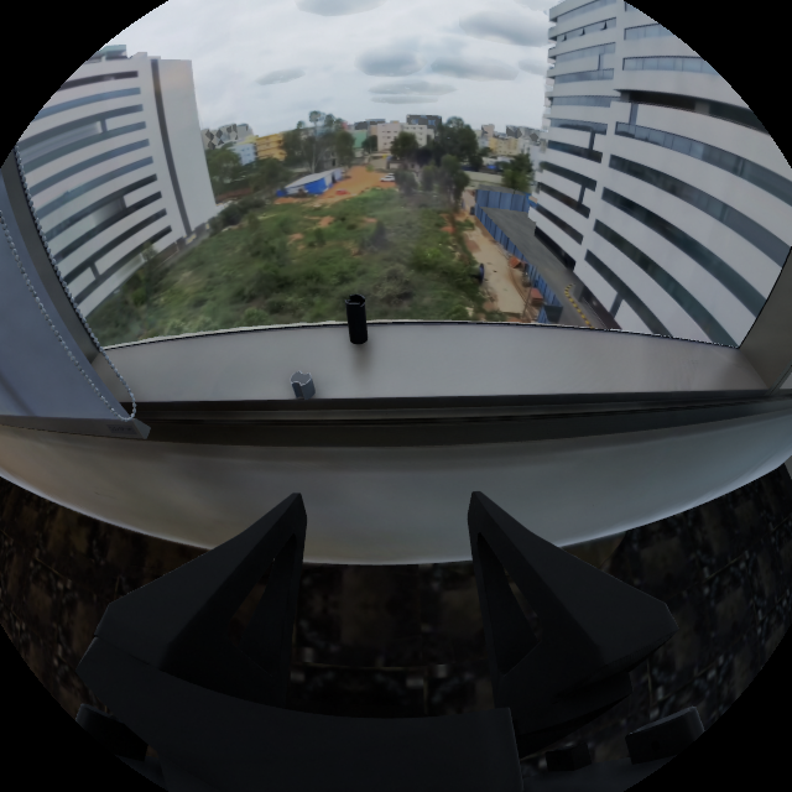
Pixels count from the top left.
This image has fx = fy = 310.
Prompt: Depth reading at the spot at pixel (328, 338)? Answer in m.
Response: 0.403m

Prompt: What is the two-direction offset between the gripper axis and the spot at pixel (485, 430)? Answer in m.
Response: Right by 0.121m, down by 0.123m

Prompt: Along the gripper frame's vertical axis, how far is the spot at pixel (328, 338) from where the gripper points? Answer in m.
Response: Down by 0.024m

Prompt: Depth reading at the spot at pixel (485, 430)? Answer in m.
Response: 0.384m

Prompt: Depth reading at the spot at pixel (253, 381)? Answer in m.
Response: 0.352m

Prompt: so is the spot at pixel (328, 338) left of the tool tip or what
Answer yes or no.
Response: Yes

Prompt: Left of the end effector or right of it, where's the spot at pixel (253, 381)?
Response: Left

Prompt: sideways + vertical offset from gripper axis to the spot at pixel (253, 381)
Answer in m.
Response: Left by 0.165m, down by 0.055m

